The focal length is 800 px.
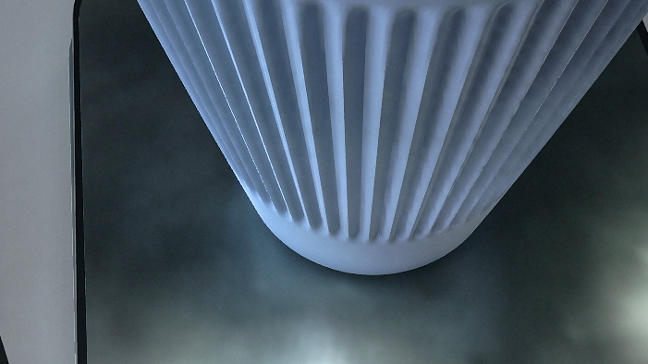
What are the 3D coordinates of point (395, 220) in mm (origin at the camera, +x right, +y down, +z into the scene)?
(11, 6, 125)

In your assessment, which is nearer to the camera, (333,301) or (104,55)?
(333,301)

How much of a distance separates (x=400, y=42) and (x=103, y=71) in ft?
0.413

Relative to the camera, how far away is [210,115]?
0.114m

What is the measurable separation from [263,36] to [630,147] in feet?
0.399

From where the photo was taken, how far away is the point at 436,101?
0.089 m

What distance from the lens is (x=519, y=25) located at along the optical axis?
74 millimetres

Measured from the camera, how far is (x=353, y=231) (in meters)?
0.134

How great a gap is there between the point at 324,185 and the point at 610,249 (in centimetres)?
7.9

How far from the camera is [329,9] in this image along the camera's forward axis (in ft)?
0.236

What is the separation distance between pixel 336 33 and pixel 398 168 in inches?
1.32

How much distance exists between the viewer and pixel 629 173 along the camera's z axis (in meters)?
0.173

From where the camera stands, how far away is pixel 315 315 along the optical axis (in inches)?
6.25

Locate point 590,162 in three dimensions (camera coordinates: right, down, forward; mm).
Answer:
(58, -4, 174)

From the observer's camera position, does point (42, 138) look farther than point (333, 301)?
Yes

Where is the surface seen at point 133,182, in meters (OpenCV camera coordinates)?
(-0.041, 0.000, 0.173)

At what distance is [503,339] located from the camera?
0.156 metres

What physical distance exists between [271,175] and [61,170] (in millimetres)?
115

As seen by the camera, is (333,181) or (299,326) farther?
(299,326)

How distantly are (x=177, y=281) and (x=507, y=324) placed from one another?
67mm

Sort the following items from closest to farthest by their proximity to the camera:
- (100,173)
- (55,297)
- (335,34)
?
(335,34) < (100,173) < (55,297)

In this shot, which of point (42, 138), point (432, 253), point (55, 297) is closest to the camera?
point (432, 253)

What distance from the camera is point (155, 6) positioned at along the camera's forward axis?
3.55 inches
